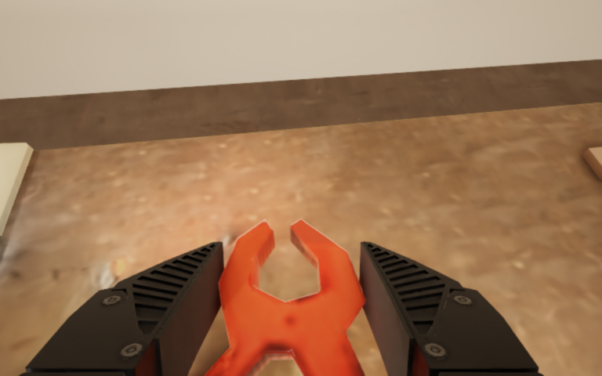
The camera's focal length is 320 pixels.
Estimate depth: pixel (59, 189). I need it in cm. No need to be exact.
~26 cm.
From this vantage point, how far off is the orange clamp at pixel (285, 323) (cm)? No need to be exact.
~13 cm.
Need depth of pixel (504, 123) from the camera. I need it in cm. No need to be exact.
~30 cm.
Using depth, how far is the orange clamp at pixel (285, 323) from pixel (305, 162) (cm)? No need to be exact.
~17 cm.
